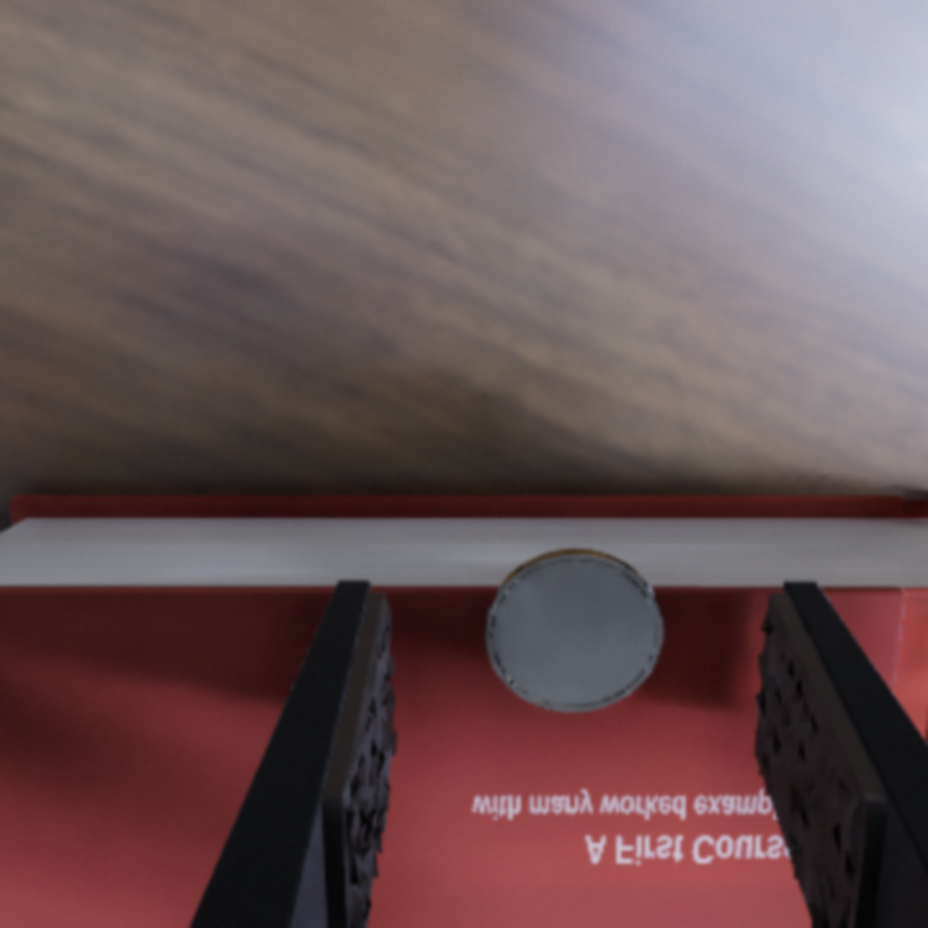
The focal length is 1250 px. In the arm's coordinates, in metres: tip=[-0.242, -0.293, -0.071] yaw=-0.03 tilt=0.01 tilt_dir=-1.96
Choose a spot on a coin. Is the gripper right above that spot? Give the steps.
Coin: pixel (604, 645)
Spot straight below the gripper: (571, 641)
Gap right in the image ≈ 0.004 m
Gap up in the image ≈ 0.000 m
Image right, in the arm's axes = (cos(yaw), sin(yaw)) = (cos(-0.03), sin(-0.03)) = (1.000, -0.030)
Image up, in the arm's axes = (-sin(yaw), cos(yaw)) = (0.030, 1.000)
Move = gap right · image right + gap up · image up = 0.004 · (1.000, -0.030) + 0.000 · (0.030, 1.000) = (0.004, 0.000) m
Target = tip + move = (-0.242, -0.293) + (0.004, 0.000) = (-0.238, -0.293) m
Distance to move = √(0.004² + 0.000²) = 0.004 m
Lined up (within 0.02 m)? 0.004 < 0.02, so yes
